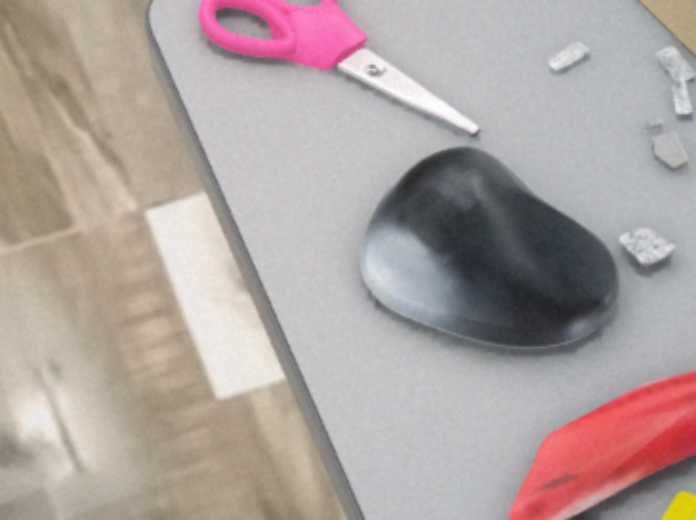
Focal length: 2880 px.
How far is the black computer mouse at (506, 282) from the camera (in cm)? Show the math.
Physical size ≈ 9.9 cm
Edges: (387, 189), (578, 338)
Apparent size = √((578 − 387)² + (338 − 189)²) = 242 px
Depth = focal length × physical size / apparent size = 2880 × 9.9 / 242 = 117.8 cm
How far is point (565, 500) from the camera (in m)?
1.093
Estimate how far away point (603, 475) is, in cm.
109.6
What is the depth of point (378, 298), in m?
1.163
